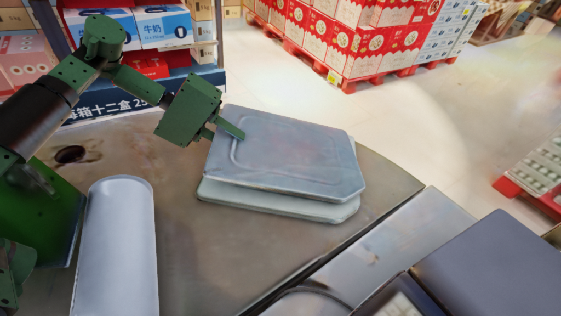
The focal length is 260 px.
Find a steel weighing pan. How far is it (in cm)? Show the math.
Position in the image: (255, 161)
Edge pixels: (212, 139), (361, 172)
Size in the image = √((361 − 212)² + (172 − 139)²) = 153 px
Actual size ≈ 34.7 cm
Distance = focal length × actual size ÷ size in the image = 260 × 34.7 ÷ 153 = 59.0 cm
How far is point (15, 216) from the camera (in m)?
0.389
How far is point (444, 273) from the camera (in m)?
0.365
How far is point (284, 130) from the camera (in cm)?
65.0
